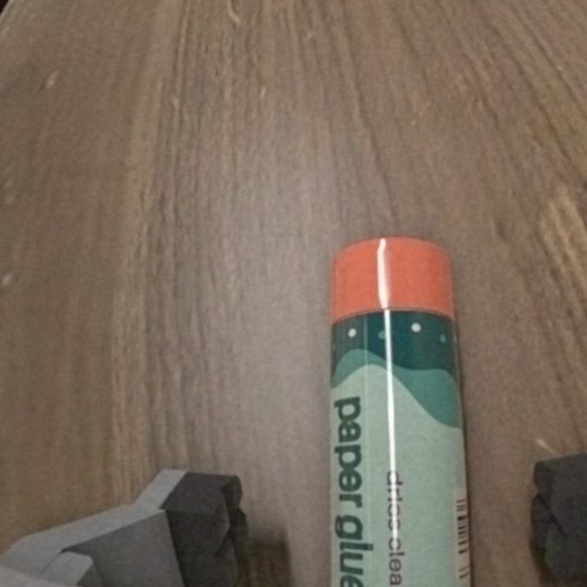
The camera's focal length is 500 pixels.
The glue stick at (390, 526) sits 0.079 m from the camera.
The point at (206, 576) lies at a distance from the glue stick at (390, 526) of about 0.033 m.
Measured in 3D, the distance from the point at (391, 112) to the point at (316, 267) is 0.057 m.
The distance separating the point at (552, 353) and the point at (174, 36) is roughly 0.176 m.
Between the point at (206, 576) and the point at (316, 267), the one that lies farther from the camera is the point at (316, 267).
